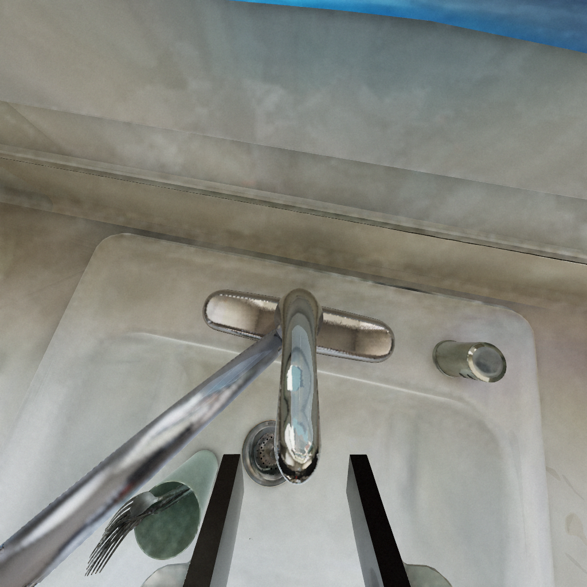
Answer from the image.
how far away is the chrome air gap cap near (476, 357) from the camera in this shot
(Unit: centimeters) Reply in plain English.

From the lens, the chrome air gap cap near (476, 357) is about 21.8 cm away.

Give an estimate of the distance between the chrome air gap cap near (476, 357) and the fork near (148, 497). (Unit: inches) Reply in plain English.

The estimated distance from the fork near (148, 497) to the chrome air gap cap near (476, 357) is 17.8 in.

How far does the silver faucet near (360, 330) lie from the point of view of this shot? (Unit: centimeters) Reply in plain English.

The distance from the camera to the silver faucet near (360, 330) is 26.2 cm.

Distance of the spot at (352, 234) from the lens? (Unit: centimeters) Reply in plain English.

The distance from the camera to the spot at (352, 234) is 25.3 cm.

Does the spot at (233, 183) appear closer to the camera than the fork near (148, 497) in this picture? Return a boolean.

true

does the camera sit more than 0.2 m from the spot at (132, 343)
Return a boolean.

true

